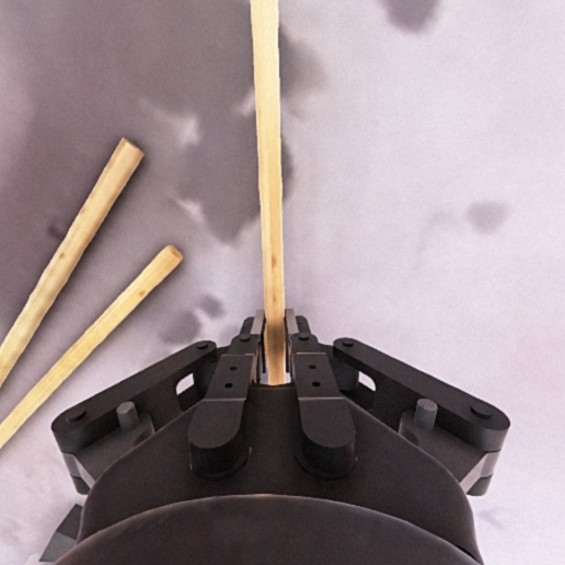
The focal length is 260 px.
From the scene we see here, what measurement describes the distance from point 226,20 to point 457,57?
4.98 inches

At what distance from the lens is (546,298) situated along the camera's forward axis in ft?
0.60

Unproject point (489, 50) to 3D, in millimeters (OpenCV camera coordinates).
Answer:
(110, -122, 156)

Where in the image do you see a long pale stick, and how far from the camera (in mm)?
[271,187], 121 mm

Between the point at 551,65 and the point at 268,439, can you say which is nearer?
the point at 268,439

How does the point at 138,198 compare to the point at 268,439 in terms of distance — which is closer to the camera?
the point at 268,439

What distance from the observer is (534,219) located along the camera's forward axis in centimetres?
17.3

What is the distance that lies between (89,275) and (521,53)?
289 mm

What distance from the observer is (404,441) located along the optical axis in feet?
0.21

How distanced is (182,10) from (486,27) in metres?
0.16

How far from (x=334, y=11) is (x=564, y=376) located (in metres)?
0.28

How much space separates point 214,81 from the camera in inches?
6.17

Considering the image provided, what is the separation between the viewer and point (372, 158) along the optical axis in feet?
0.54

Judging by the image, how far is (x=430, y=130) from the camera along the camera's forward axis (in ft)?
0.54

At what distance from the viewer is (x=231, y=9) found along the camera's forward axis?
15.1 cm

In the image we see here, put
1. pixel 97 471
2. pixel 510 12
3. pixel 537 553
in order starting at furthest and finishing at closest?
pixel 537 553 → pixel 510 12 → pixel 97 471

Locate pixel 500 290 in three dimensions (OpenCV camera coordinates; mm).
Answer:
(145, 7, 182)

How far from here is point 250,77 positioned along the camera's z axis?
0.514ft
